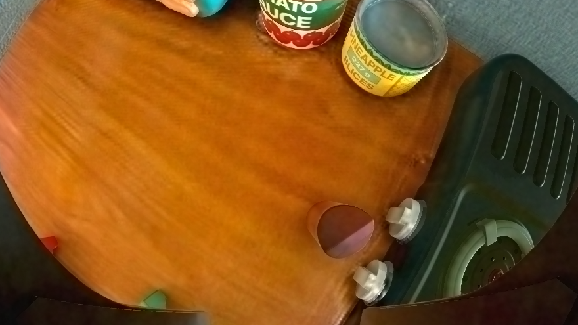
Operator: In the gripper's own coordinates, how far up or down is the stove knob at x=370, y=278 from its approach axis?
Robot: 36 millimetres down
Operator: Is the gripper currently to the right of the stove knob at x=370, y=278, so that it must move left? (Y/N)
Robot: N
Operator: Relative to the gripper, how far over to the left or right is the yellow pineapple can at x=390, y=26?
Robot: 73 millimetres to the right
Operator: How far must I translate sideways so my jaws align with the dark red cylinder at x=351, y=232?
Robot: 32 millimetres to the right
